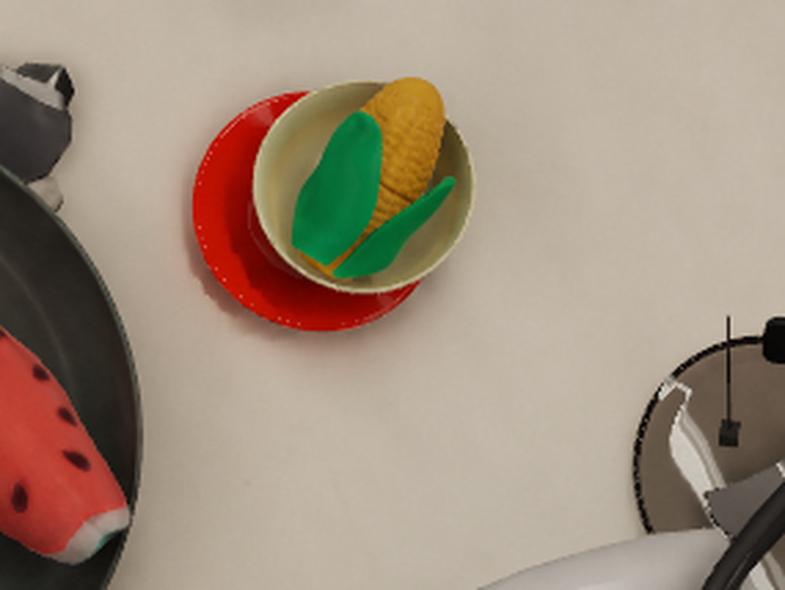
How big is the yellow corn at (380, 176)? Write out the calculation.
Physical size ≈ 7.6 cm
Endpoints: (305, 262), (443, 105)
Size in the image = sqrt((443 - 305)^2 + (262 - 105)^2) = 209 px
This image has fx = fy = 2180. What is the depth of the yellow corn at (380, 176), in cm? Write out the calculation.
Distance from the camera = focal length * physical size / size in the image = 2180 * 7.6 / 209 = 79.3 cm
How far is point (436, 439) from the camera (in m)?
0.827
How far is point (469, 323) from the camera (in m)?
0.838
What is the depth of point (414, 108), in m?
0.790
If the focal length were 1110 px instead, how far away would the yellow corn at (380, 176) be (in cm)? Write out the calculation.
Distance from the camera = focal length * physical size / size in the image = 1110 * 7.6 / 209 = 40.4 cm
